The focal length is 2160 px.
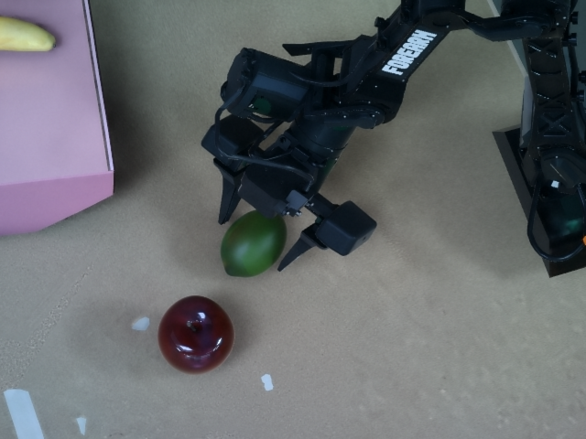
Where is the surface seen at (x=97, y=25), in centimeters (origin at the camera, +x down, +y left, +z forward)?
(-20.6, 20.7, 229.0)

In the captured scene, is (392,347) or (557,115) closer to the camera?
(557,115)

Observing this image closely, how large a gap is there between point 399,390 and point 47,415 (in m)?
0.351

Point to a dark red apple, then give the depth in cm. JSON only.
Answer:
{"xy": [189, 331], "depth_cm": 208.3}

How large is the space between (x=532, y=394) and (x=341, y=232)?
26.9cm

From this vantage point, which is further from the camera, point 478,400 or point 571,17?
point 478,400

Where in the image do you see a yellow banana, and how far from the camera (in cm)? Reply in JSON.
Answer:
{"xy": [16, 32], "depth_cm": 211.3}

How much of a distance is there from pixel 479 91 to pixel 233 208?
316 mm

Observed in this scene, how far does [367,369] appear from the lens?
2166 mm

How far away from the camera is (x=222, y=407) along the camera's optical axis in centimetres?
213.7

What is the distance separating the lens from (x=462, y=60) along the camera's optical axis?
231.4cm

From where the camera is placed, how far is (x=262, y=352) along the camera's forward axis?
216.3 cm

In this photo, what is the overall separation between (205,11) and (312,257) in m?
0.302

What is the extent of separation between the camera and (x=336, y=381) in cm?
215.8

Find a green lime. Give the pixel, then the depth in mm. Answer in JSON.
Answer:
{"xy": [254, 252], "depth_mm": 2146}

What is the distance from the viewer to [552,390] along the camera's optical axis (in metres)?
2.177

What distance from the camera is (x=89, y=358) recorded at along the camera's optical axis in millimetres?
2144

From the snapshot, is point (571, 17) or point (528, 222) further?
point (528, 222)

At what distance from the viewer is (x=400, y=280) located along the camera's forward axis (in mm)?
2208

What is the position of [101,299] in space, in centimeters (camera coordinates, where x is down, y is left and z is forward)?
(8.0, 19.3, 216.9)
